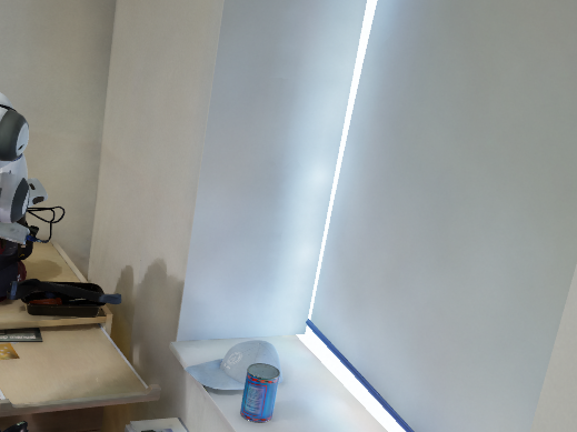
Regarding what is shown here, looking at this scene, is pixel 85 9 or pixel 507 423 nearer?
pixel 507 423

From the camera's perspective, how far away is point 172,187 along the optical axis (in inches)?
109.90

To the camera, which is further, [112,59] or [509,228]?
[112,59]

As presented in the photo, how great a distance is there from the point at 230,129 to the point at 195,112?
0.340 feet

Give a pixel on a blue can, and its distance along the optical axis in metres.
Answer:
[260,391], 2.408 metres

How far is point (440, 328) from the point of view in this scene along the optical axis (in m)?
2.319

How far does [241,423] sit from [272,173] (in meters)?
0.639

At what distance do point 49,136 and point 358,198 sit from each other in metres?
1.074

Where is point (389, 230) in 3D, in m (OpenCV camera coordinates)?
(0.234, 0.033, 2.525)

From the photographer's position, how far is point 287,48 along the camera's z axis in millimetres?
2604

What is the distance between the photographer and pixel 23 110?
320.4 cm

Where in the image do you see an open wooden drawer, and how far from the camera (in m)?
[27, 387], 2.594 m

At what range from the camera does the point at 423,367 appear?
7.808ft

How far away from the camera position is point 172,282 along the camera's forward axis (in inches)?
109.92

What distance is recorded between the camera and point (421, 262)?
7.856ft

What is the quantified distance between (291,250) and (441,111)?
653 millimetres

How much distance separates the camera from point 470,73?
7.357ft

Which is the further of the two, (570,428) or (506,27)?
(506,27)

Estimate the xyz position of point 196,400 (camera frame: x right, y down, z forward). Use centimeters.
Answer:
(-22.4, 44.8, 264.8)
